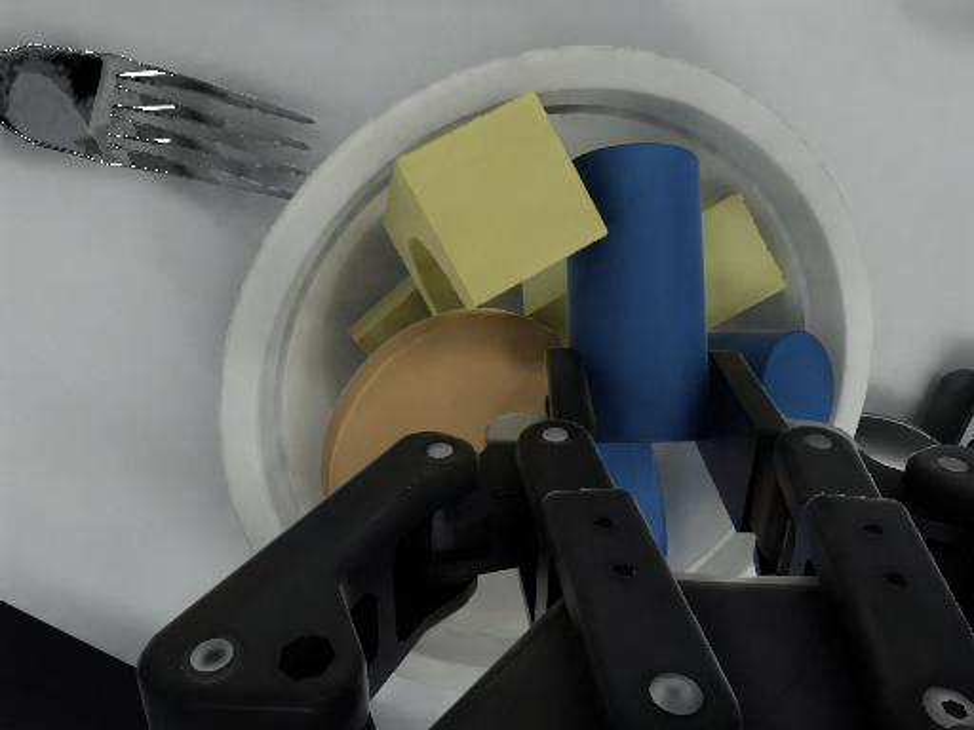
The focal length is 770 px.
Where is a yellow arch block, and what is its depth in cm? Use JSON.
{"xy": [499, 232], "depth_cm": 14.1}
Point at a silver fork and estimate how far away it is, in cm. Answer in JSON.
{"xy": [50, 116], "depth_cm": 17.6}
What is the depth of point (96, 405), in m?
0.20
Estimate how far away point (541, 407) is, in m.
0.20
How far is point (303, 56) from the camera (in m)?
0.19
